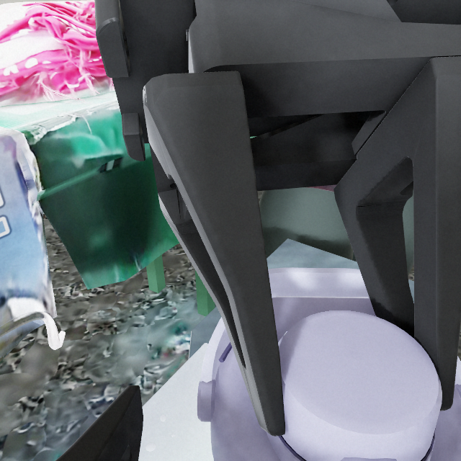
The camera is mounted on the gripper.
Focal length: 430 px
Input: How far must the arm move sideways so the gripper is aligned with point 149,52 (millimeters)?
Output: 41 to the left
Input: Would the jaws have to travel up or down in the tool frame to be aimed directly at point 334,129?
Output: up
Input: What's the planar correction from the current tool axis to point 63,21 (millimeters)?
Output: 166 to the left, 102 up
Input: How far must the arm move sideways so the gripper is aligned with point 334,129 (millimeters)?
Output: 15 to the right
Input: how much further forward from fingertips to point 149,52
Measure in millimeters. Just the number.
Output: 33
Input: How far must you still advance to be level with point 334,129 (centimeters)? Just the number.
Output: 5.5
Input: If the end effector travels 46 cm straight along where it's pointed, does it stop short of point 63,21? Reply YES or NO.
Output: NO
